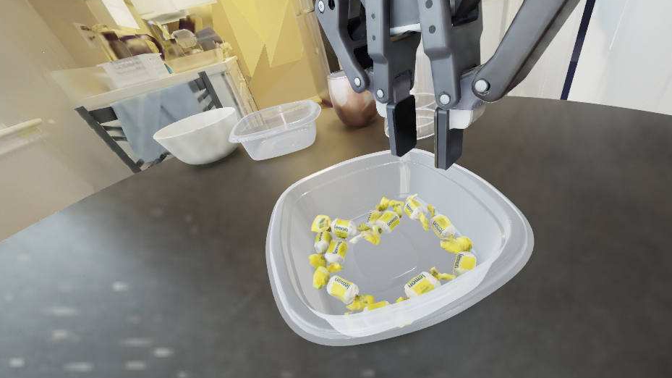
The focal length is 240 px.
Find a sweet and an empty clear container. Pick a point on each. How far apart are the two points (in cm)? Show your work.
Sweet: pixel (388, 219), depth ≈ 23.1 cm
Empty clear container: pixel (273, 132), depth ≈ 40.3 cm
Gap in the image plane ≈ 20.8 cm
Depth gap = 40.3 - 23.1 = 17.2 cm
Straight-line distance = √(gap in the image plane² + depth gap²) = √(20.8² + 17.2²) = 27.0 cm
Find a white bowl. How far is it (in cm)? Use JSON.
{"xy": [210, 128], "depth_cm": 44.8}
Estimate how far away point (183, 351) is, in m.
0.183
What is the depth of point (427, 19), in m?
0.100
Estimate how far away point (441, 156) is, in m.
0.140
